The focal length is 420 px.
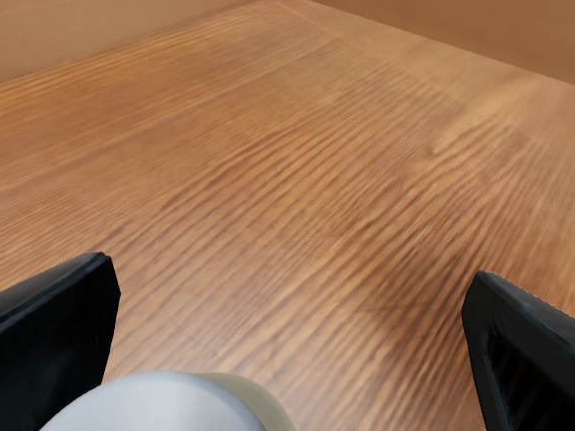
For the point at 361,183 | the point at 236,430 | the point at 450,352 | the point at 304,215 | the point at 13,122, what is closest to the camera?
the point at 236,430

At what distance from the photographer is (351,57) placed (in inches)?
20.60

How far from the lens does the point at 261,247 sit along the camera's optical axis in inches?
11.41

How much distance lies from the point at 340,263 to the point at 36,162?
251 mm

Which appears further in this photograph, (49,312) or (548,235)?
(548,235)

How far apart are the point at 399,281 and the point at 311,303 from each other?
0.201 ft

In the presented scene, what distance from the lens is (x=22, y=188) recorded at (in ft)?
1.033

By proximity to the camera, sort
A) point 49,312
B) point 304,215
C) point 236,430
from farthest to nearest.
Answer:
point 304,215 → point 49,312 → point 236,430

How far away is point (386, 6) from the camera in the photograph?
1.970 ft

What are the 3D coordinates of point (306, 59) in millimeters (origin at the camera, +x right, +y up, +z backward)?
(23, 187, -510)

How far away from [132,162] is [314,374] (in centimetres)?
22.4

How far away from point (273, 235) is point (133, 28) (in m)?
0.361

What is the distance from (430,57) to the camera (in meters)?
0.540

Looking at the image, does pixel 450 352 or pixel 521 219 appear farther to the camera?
pixel 521 219

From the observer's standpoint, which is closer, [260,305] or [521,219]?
[260,305]

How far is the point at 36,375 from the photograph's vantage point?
0.070m

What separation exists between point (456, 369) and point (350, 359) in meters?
0.059

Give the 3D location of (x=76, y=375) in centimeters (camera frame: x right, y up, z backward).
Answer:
(-4.1, -3.1, -8.2)

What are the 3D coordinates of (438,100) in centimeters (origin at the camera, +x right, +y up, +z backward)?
(16.4, 12.5, -46.0)

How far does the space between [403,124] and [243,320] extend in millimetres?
268

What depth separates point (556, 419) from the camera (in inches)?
2.80

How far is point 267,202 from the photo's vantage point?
32.3 cm

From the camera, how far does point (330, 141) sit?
38.8 cm
